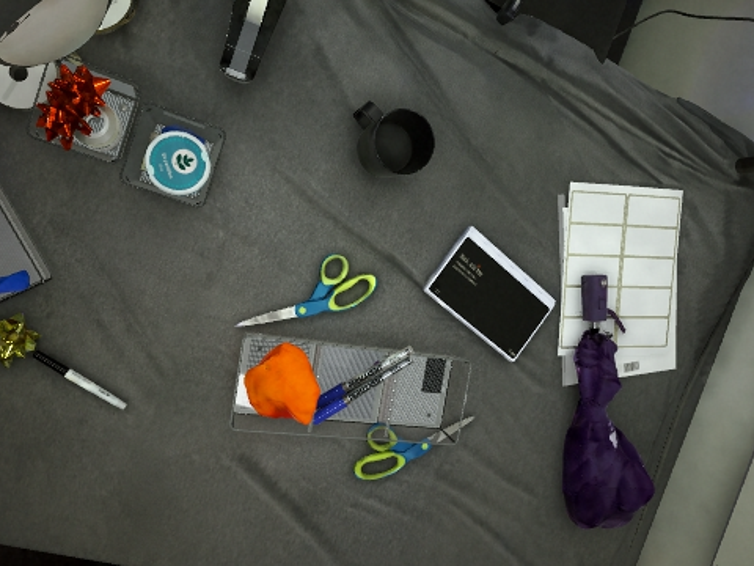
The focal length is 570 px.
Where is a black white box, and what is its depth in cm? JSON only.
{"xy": [492, 312], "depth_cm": 87.8}
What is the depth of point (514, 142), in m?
0.88
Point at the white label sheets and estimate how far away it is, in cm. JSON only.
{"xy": [610, 224], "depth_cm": 93.0}
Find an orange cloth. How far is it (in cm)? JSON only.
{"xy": [283, 396], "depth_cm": 76.0}
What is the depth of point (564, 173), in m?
0.90
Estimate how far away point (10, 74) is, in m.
0.69
